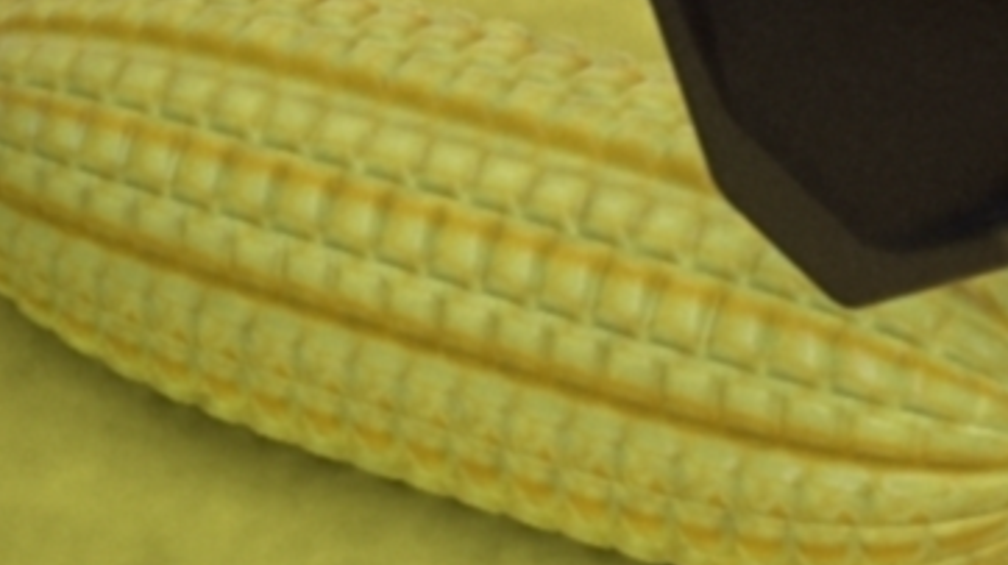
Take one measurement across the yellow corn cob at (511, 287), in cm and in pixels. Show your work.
Actual span ≈ 3.3 cm
Edge pixels: (443, 494), (592, 47)
Apparent span = √((592 - 443)² + (494 - 47)²) = 471 px
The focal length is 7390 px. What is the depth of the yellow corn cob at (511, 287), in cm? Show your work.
Depth = focal length · actual span / apparent span = 7390 · 3.3 / 471 = 51.8 cm
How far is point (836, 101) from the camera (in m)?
0.424
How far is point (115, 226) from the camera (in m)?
0.520
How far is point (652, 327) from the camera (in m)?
0.496
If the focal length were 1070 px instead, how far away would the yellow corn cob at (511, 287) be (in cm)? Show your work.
Depth = focal length · actual span / apparent span = 1070 · 3.3 / 471 = 7.5 cm
